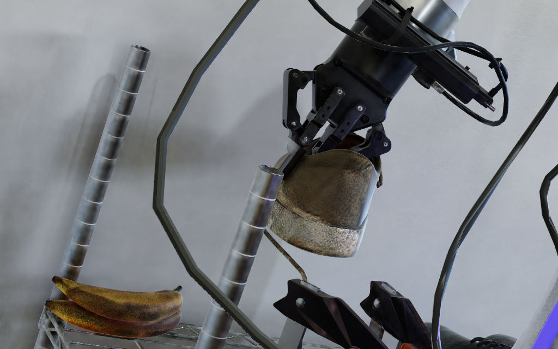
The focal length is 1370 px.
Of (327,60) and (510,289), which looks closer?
(327,60)

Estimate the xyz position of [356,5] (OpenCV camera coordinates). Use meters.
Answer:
(0.090, -0.195, 1.582)

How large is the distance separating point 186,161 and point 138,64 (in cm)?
16.2

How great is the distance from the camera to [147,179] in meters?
1.55

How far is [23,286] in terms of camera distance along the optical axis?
152.9cm

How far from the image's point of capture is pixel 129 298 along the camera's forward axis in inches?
57.72

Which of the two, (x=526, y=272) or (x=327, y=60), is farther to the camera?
(x=526, y=272)

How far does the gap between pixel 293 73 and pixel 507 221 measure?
56.4 centimetres

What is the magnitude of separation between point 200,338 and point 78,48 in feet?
1.44

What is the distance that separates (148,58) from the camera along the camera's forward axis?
56.92 inches

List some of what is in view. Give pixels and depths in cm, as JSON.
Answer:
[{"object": "yellow brown banana", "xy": [131, 307], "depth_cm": 146.4}, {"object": "metal wire shelf rack", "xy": [119, 103], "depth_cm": 145.0}]

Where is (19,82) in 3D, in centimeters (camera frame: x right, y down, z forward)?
(-27.4, -9.8, 144.5)

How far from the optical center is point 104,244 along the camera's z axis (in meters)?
1.55

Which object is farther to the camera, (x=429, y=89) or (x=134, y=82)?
(x=429, y=89)

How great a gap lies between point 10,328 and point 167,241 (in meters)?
0.20

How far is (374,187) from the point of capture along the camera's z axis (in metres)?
1.34

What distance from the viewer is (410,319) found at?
3.440 ft

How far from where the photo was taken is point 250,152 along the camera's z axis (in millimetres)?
1591
